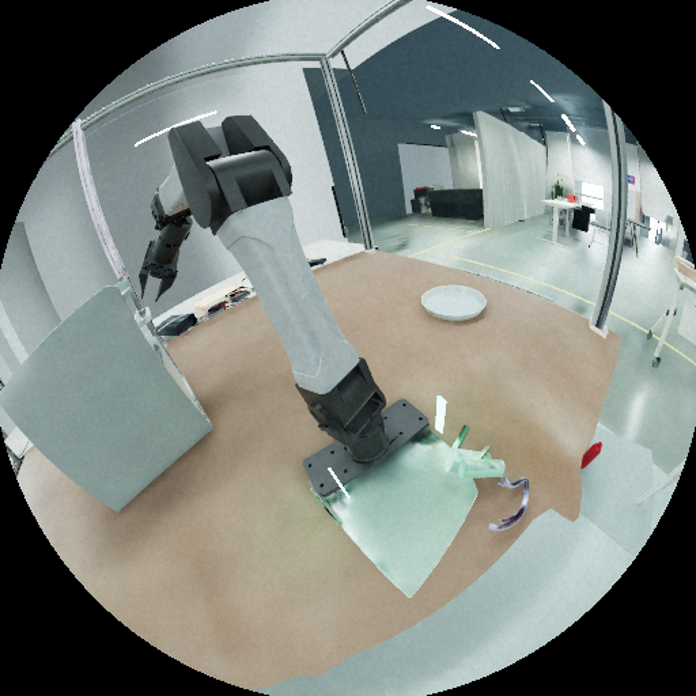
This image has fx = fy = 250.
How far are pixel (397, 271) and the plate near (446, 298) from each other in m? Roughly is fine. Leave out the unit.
0.32
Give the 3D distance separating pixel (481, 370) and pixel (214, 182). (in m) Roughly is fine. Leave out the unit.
0.50
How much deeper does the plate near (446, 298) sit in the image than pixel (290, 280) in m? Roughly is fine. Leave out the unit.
0.46
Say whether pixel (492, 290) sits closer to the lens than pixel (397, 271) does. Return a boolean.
true
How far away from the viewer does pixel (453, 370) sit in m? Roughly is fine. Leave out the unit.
0.45
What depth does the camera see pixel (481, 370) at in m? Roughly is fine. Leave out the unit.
0.43
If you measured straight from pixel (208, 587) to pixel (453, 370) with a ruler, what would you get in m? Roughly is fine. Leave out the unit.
0.57
